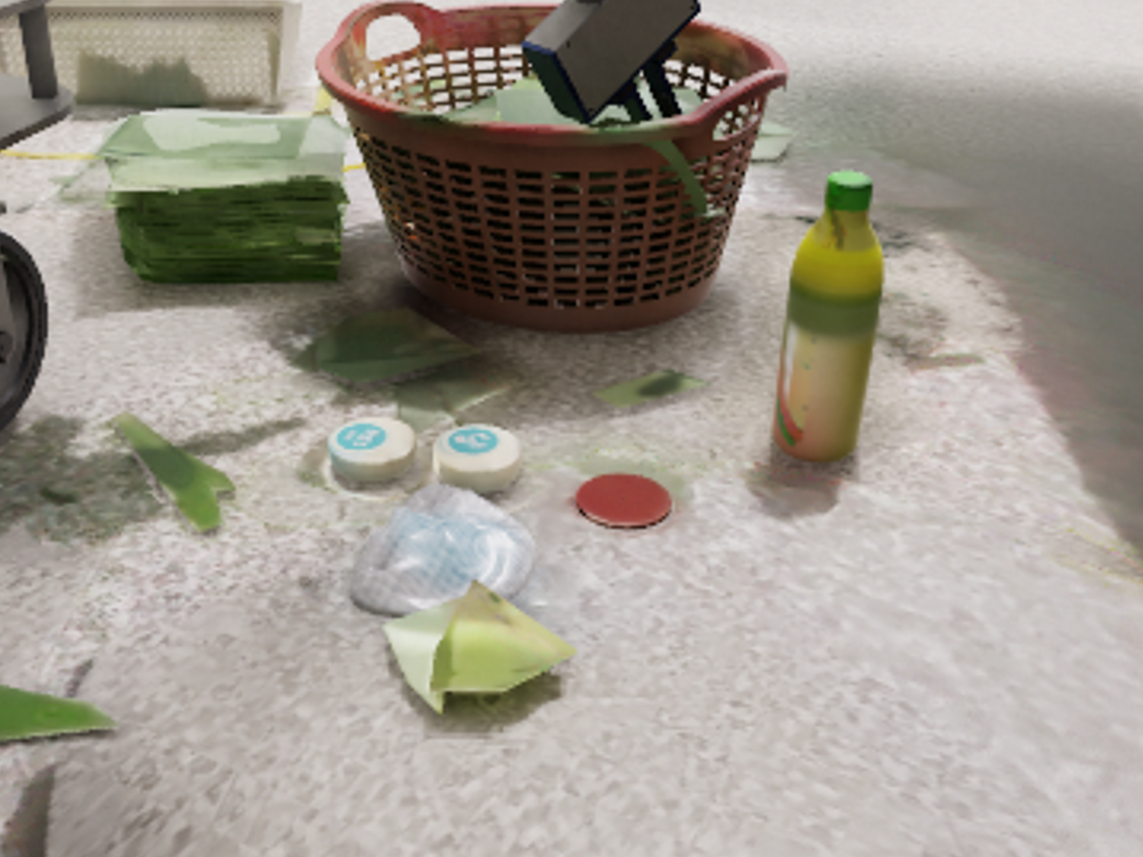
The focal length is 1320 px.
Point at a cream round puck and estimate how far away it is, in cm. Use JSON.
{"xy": [380, 447], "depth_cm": 102.7}
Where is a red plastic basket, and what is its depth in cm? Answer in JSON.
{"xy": [756, 62], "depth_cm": 132.4}
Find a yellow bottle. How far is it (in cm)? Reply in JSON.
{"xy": [842, 266], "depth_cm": 97.3}
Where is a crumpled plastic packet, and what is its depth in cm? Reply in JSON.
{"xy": [412, 575], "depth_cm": 89.6}
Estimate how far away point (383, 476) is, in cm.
102.0
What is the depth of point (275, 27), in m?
1.825
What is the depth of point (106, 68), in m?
1.851
